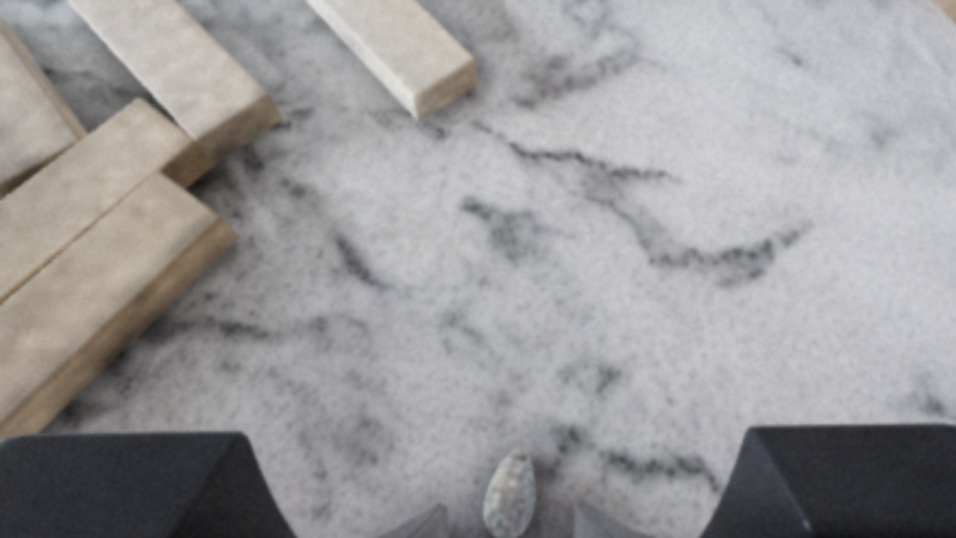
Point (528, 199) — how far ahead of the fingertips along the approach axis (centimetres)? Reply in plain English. 7.1 cm.
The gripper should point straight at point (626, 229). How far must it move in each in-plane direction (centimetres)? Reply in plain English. That's 3.7 cm to the right and 4.8 cm up.
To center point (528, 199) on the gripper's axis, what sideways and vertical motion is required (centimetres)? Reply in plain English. The sideways and vertical offset from the gripper's axis to point (528, 199) is 0.6 cm to the right and 5.6 cm up.
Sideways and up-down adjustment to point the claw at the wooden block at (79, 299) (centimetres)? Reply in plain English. You'd go 11.1 cm to the left and 4.7 cm up.
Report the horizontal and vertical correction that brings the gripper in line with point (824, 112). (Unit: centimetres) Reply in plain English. Jog 11.4 cm to the right and 7.6 cm up.
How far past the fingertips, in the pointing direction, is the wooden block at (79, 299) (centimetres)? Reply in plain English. 3.1 cm or so.
